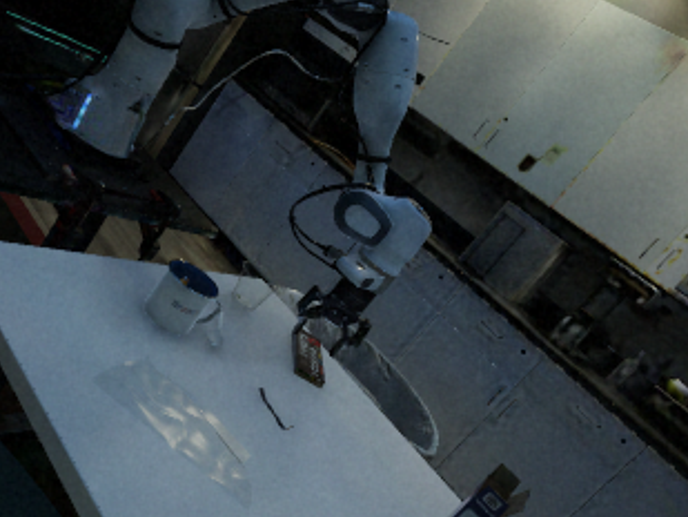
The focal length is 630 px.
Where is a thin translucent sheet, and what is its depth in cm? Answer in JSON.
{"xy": [197, 431], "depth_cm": 85.1}
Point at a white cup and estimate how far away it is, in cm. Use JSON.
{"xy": [177, 301], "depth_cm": 100.2}
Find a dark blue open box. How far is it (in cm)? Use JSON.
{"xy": [490, 509], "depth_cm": 88.8}
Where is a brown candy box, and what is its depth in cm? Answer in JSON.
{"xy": [310, 350], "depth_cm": 126.6}
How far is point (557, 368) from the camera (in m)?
2.47
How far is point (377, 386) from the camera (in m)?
1.60
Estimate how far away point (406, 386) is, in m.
1.55
